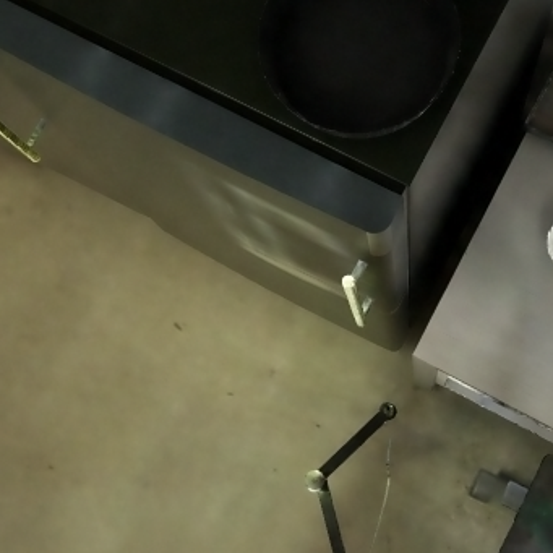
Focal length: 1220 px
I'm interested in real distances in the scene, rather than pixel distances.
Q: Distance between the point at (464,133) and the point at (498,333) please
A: 0.54 meters
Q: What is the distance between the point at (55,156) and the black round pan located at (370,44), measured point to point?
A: 1.53 meters
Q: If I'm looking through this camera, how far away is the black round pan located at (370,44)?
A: 1.74 meters
